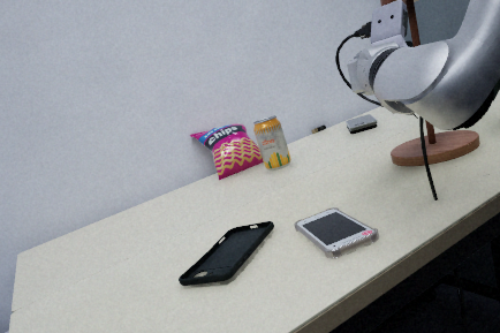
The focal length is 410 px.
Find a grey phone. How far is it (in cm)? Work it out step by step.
Pixel: (368, 120)
Opposite edges: (348, 126), (374, 118)
Span in the image = √((374 - 348)² + (126 - 118)²) = 27 px
True span ≈ 7.5 cm
Distance = focal length · true span / span in the image = 410 · 7.5 / 27 = 113.9 cm
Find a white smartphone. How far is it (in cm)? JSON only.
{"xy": [342, 239], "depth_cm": 46.2}
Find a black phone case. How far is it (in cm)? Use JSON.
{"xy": [243, 237], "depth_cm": 58.0}
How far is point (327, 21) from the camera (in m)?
1.289
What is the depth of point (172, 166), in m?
1.082
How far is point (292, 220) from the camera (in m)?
0.598
